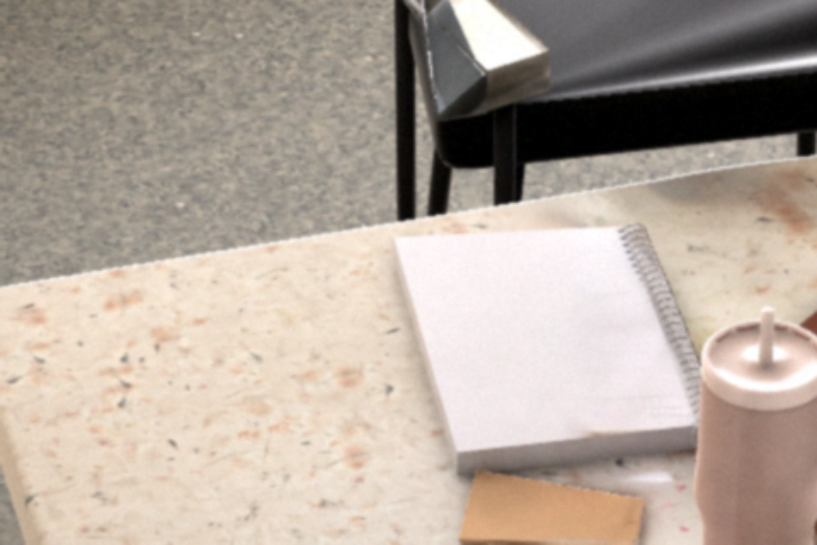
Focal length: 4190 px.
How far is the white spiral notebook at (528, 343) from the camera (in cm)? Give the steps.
Real size ≈ 21.4 cm
Opposite edges: (422, 356), (685, 326)
Apparent size = √((685 - 422)² + (356 - 326)²) = 265 px
Depth = focal length × real size / apparent size = 4190 × 21.4 / 265 = 338.4 cm
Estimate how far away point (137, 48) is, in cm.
527.3
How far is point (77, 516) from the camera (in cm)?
318.6
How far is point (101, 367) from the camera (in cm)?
334.4
